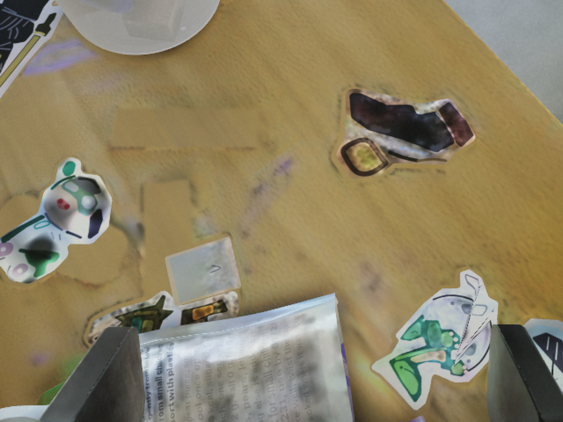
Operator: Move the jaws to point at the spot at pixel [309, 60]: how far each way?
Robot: 11 mm to the left and 48 mm up should do it.
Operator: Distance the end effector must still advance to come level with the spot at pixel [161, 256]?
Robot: Around 157 mm to go.
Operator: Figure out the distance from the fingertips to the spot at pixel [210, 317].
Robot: The fingertips are 158 mm from the spot at pixel [210, 317].
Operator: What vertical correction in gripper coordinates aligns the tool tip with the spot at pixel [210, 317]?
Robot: For the arm to point straight at the spot at pixel [210, 317], its up/down shift in the gripper frame is 59 mm down.
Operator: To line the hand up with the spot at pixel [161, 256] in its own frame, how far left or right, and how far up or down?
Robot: Aligning the claw with the spot at pixel [161, 256] in the gripper frame takes 78 mm to the left and 36 mm down.
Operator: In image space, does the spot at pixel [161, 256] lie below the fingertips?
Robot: No.
